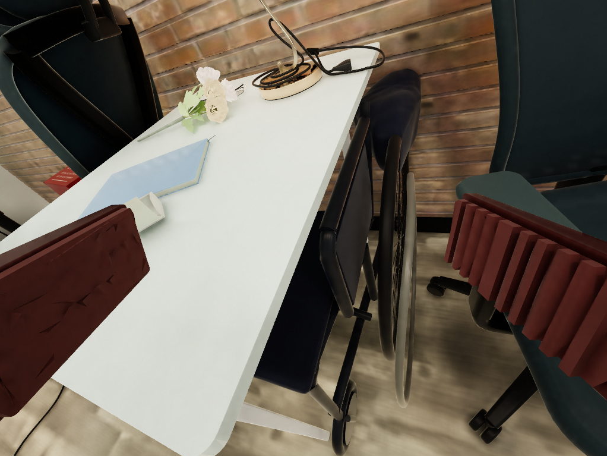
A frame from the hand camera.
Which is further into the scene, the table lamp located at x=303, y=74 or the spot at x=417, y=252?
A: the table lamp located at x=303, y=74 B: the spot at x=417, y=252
B
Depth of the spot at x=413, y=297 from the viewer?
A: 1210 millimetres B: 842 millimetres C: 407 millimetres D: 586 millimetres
B
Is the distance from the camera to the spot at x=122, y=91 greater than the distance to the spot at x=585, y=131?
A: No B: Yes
B
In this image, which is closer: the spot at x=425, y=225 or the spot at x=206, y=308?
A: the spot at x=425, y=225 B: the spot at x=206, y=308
B
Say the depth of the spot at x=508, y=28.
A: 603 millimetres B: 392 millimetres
B
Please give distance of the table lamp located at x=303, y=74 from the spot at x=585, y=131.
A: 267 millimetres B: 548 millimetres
B
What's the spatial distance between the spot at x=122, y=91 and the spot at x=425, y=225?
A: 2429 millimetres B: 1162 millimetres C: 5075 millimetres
B
